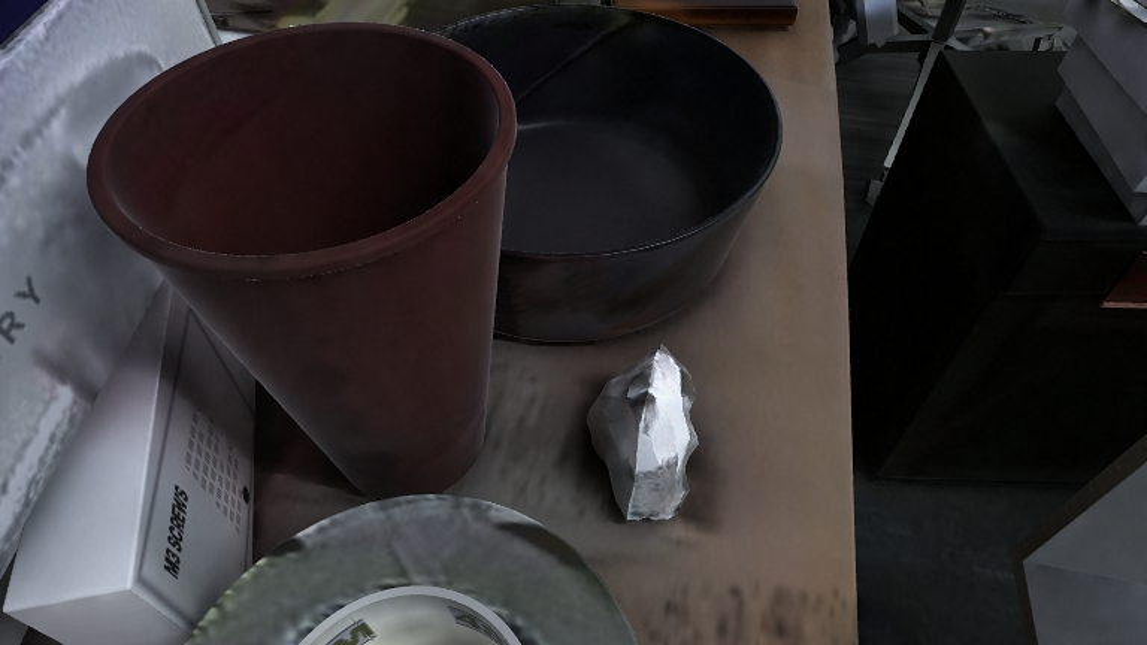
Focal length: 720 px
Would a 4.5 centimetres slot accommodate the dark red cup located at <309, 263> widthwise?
No
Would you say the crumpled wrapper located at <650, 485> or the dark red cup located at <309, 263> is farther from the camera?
The crumpled wrapper
